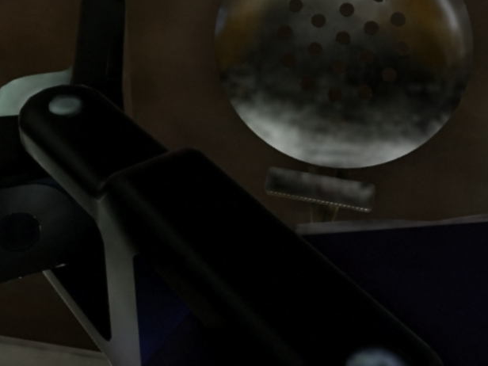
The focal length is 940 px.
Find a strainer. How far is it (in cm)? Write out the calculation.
Position in the image: (288, 104)
Endpoints: (214, 44), (472, 44)
Size in pixels = 472 - 214 = 258 px
True size ≈ 4.4 cm
Depth = focal length × true size / size in pixels = 940 × 4.4 / 258 = 16.0 cm
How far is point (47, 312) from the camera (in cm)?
22.1
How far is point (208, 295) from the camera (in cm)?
8.5
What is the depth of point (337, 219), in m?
0.225
